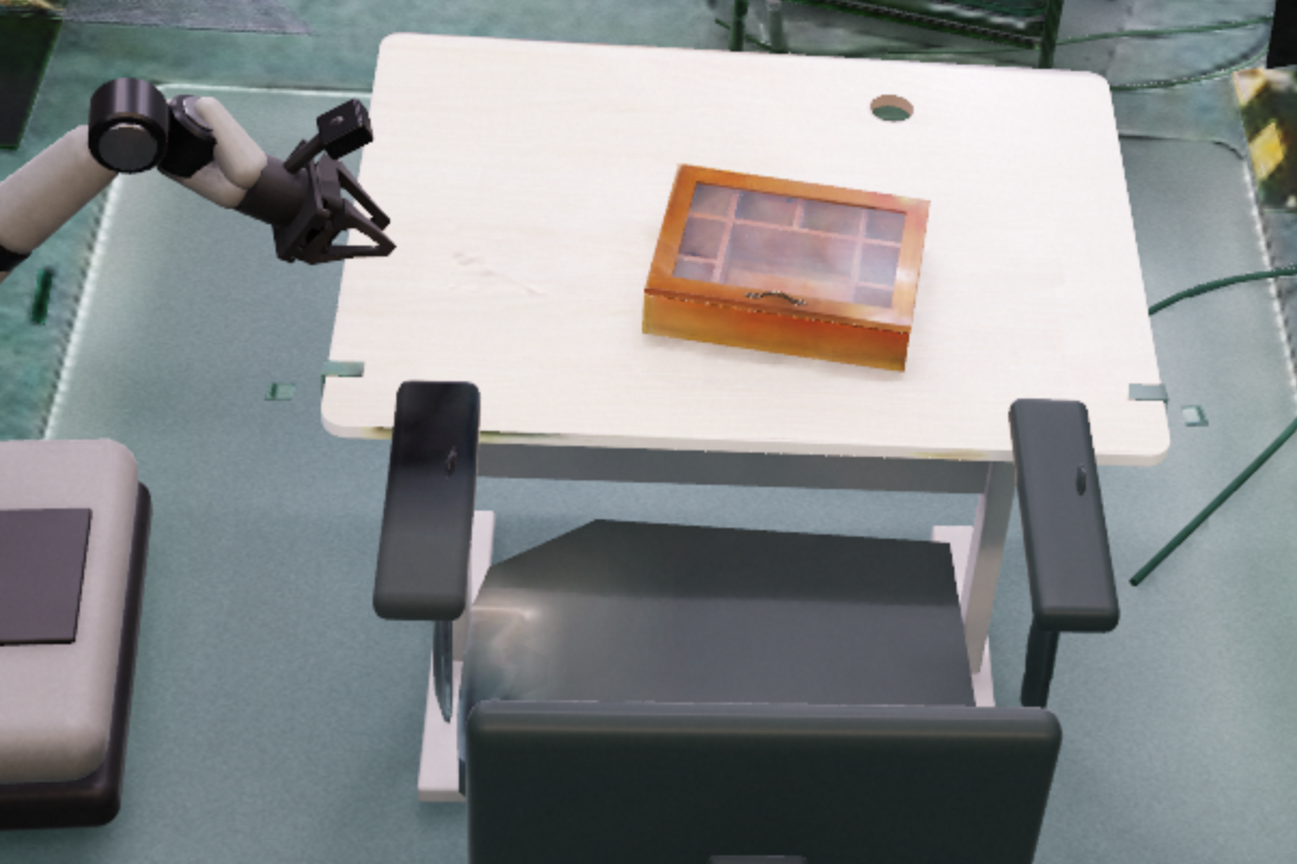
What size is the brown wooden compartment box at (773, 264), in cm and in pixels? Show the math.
True size: about 25.8 cm
Endpoints: (655, 247), (917, 286)
Apparent size = sqrt((917 - 655)^2 + (286 - 247)^2) = 265 px
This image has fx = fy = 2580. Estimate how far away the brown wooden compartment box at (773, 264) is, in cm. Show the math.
Depth = focal length * true size / apparent size = 2580 * 25.8 / 265 = 251.2 cm
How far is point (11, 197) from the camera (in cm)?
217.5
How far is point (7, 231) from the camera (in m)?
2.18
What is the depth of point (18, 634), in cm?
281.3
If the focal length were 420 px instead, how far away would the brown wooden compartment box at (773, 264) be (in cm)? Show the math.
Depth = focal length * true size / apparent size = 420 * 25.8 / 265 = 40.9 cm
